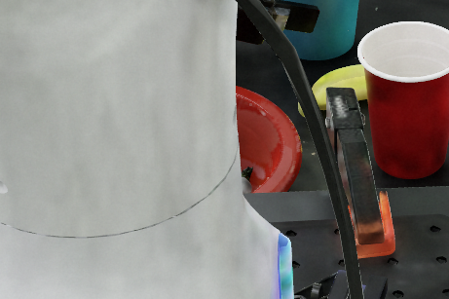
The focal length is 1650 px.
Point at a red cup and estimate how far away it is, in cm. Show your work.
Position in the image: (425, 100)
Endpoints: (410, 21), (410, 178)
Apparent span = 178 - 21 = 157 px
Physical span ≈ 11.5 cm
Depth = focal length * physical span / apparent span = 1650 * 11.5 / 157 = 120.9 cm
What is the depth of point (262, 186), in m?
1.12
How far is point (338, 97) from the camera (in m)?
0.90
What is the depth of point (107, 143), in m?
0.58
